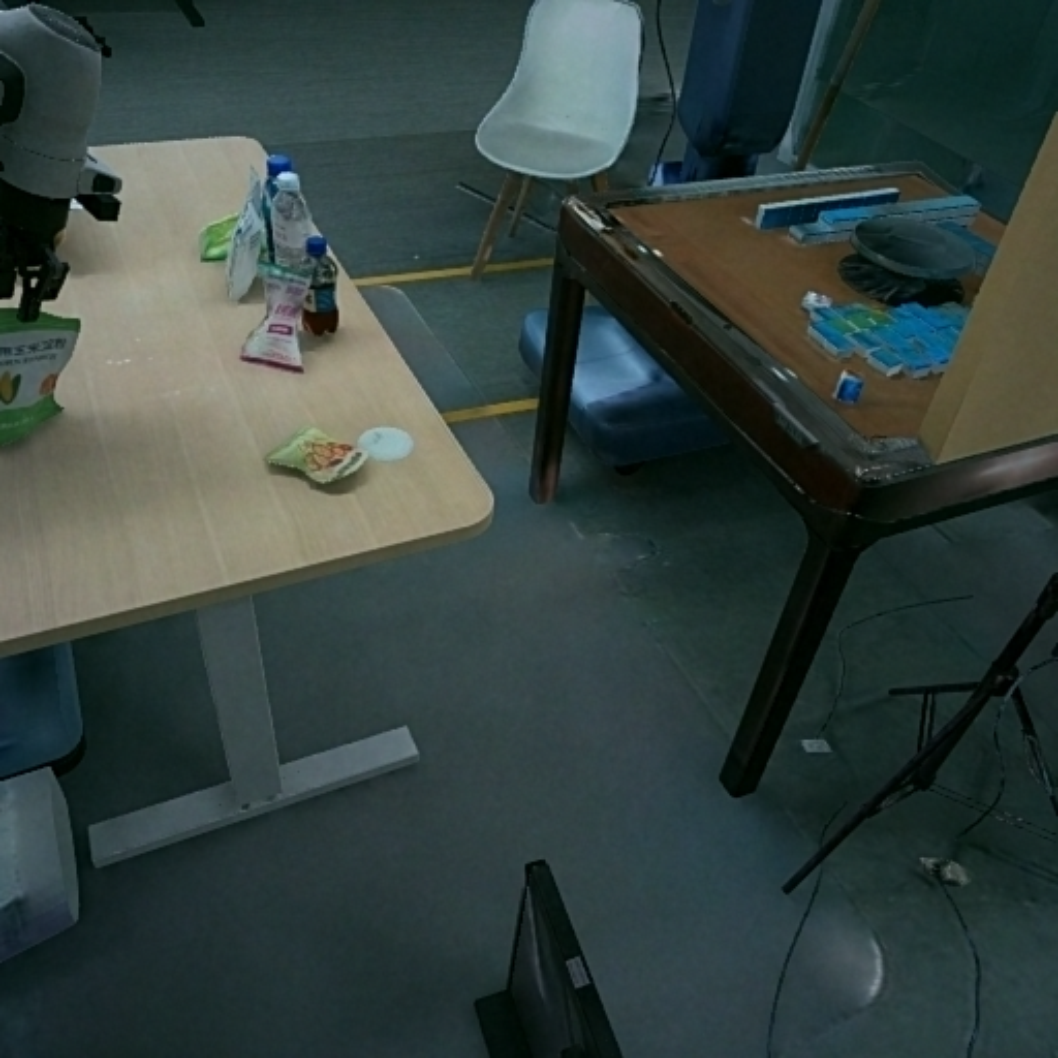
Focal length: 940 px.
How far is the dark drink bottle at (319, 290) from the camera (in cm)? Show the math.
True size ≈ 12.5 cm
Endpoints: (317, 254), (323, 334)
Apparent size = √((323 − 317)² + (334 − 254)²) = 80 px
Distance = focal length × true size ÷ apparent size = 940 × 12.5 ÷ 80 = 146.9 cm
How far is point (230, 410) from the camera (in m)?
1.338
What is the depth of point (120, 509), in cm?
116.6
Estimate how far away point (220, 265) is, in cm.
165.2
